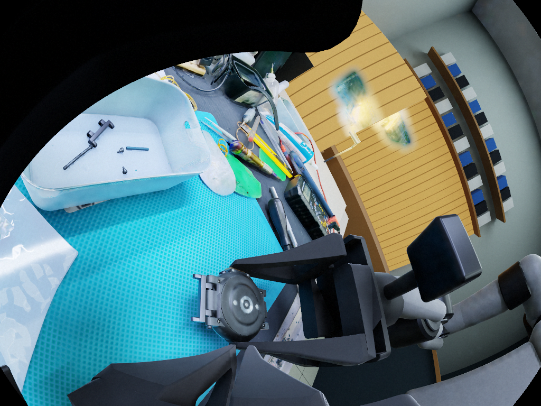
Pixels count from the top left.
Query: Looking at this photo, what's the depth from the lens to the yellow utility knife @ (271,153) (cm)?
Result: ~36.0 cm
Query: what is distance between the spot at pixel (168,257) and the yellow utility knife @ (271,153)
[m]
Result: ~0.263 m
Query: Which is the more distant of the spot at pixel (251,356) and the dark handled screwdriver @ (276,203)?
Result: the dark handled screwdriver @ (276,203)
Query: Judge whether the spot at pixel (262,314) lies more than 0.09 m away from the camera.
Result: yep
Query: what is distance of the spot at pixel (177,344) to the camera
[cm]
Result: ~11.3 cm
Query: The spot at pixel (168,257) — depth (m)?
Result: ~0.140 m
